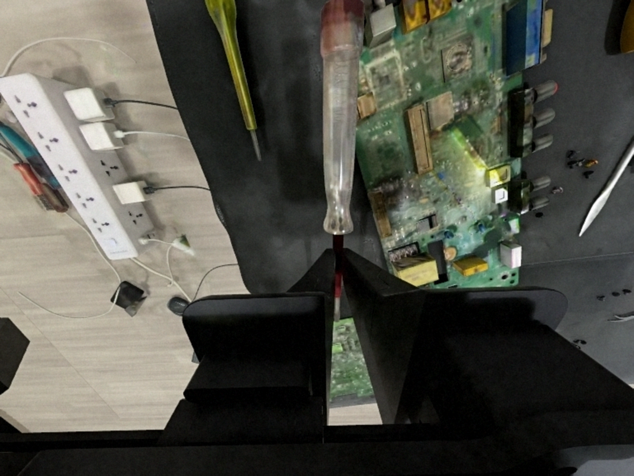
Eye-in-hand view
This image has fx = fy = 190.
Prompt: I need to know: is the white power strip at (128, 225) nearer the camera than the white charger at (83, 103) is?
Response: No.

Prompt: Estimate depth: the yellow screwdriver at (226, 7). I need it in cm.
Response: 9.1

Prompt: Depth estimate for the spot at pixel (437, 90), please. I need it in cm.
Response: 11.2

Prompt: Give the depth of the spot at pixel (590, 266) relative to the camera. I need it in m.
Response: 0.169

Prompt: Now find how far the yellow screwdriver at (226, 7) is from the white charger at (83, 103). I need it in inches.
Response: 17.8

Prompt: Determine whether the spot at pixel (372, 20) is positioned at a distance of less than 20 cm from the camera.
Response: Yes.

